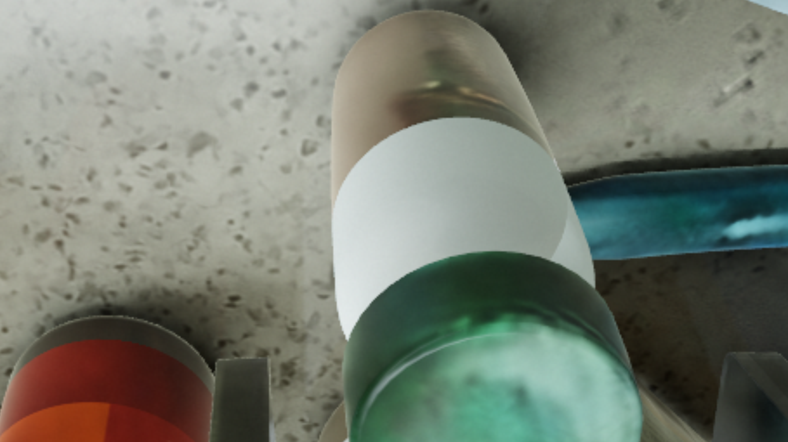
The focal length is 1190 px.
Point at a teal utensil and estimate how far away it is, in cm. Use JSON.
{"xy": [752, 196], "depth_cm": 25.8}
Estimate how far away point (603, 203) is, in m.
0.261
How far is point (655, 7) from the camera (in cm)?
24.5
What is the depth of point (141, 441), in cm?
25.9
